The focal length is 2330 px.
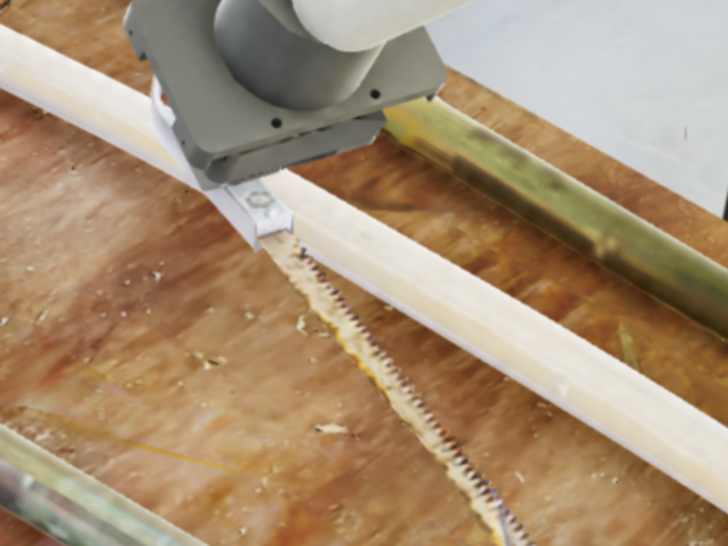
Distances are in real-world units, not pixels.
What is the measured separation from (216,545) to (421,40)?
0.670ft

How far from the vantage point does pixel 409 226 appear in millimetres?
1022

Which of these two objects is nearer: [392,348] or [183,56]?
[183,56]

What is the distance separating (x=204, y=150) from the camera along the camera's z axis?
0.794 m

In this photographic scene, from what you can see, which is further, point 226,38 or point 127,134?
point 127,134

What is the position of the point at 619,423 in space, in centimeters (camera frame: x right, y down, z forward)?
(10.0, 5.8, 90.6)

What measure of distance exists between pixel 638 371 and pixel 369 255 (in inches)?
4.76

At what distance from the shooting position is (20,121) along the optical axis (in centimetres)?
106.3

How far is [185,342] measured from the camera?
37.77 inches

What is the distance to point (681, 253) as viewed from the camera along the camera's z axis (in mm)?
978

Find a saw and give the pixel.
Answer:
(262, 204)

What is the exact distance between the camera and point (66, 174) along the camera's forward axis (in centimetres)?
103.6

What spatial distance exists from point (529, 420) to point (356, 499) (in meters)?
0.083

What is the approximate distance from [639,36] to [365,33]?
1.594 metres

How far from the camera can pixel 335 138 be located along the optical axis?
2.750ft

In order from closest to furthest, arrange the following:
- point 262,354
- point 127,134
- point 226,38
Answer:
point 226,38, point 262,354, point 127,134

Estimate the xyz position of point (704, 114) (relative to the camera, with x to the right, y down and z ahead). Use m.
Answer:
(0.327, -0.153, 2.235)

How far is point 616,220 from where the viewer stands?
39.05 inches

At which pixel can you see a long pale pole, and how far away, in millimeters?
(388, 255), 959 millimeters
